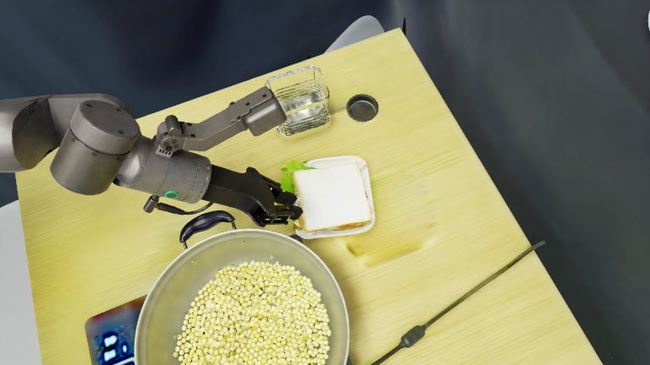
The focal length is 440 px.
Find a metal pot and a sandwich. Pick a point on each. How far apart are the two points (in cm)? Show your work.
Metal pot: pixel (190, 265), depth ≈ 62.7 cm
Sandwich: pixel (339, 204), depth ≈ 72.7 cm
Gap across the image ≈ 23.2 cm
Depth gap = 72.7 - 62.7 = 10.0 cm
Straight-line distance = √(gap across the image² + depth gap²) = √(23.2² + 10.0²) = 25.3 cm
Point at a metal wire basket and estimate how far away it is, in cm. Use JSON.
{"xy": [300, 112], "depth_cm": 83.1}
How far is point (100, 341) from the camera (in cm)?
64.3
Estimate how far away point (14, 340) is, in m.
1.420
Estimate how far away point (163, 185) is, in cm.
45.8
